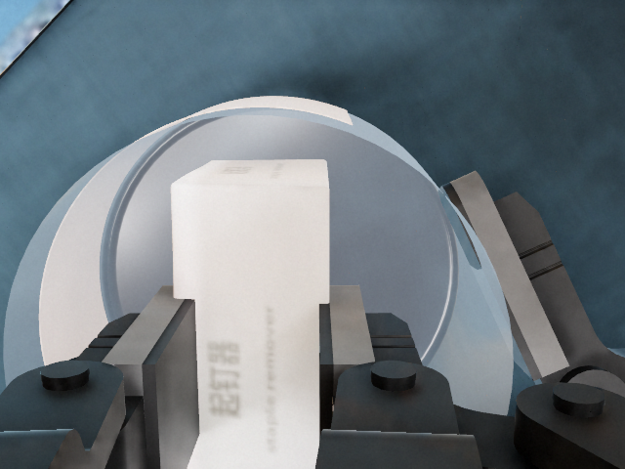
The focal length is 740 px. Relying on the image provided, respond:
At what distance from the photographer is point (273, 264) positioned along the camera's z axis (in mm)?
111

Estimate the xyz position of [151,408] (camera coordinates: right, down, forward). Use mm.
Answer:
(-19, 21, 89)

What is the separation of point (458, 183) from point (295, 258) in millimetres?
38

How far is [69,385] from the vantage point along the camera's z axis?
7.9 centimetres

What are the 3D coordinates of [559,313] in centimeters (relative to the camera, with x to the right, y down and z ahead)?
(4.4, 1.4, 13.1)

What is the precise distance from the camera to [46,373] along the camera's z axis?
79 millimetres

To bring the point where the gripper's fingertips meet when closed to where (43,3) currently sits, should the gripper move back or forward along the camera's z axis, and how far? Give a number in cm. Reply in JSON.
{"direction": "forward", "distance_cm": 3.9}

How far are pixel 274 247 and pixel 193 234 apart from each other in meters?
0.012

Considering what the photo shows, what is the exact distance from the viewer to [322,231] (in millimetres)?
109

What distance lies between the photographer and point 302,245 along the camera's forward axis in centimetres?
11.0

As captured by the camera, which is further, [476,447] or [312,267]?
[312,267]

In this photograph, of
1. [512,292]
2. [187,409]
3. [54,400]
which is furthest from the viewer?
[512,292]

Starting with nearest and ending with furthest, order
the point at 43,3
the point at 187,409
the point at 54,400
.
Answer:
the point at 54,400
the point at 187,409
the point at 43,3

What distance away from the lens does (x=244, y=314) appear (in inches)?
4.43

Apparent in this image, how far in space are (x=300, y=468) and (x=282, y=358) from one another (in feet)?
0.061

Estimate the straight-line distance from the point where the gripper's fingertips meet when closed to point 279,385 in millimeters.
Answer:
7

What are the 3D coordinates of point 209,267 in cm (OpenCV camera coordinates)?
(-1.5, 0.5, 11.2)

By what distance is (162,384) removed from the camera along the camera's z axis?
0.092 m

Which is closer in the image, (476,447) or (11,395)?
(476,447)

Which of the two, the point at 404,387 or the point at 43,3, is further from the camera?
the point at 43,3

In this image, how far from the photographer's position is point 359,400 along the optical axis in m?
0.076

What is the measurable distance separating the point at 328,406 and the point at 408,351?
1.8 centimetres

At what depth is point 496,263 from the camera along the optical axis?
129 mm

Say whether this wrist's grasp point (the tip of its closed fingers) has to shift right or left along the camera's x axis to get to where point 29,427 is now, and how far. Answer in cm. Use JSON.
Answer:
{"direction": "left", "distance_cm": 1.8}

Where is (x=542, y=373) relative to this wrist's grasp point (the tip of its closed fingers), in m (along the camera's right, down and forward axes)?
(0.048, 0.004, 0.008)

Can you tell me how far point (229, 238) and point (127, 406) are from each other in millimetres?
33
